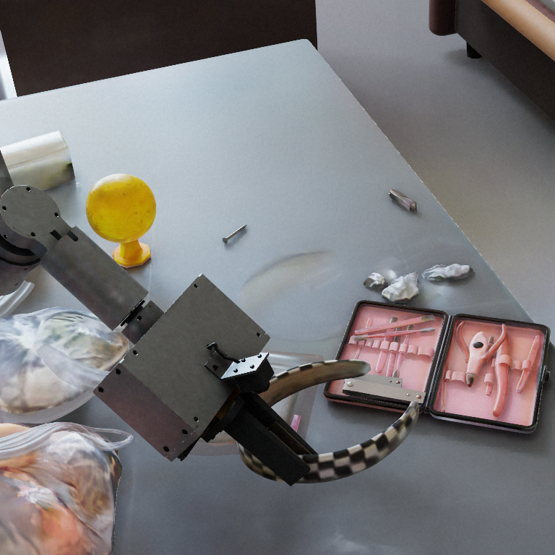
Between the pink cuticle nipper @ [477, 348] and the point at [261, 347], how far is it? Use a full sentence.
Taking depth into account, the point at [261, 347] and the pink cuticle nipper @ [477, 348] are 27.4 centimeters apart.
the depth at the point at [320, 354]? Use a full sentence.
From where the picture was taken, the point at [320, 354] is about 107.9 centimeters away.
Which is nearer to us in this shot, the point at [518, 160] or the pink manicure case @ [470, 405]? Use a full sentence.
Looking at the point at [518, 160] and the pink manicure case @ [470, 405], the camera sits closer to the pink manicure case @ [470, 405].
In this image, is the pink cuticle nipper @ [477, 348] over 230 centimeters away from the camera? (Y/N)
N
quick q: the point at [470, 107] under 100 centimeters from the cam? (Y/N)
N
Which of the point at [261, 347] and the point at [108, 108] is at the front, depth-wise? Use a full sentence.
Of the point at [261, 347] and the point at [108, 108], the lower depth value goes to the point at [261, 347].
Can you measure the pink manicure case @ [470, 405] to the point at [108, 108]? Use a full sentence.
Going straight from the pink manicure case @ [470, 405] to the point at [108, 108] covers 77.1 centimeters.
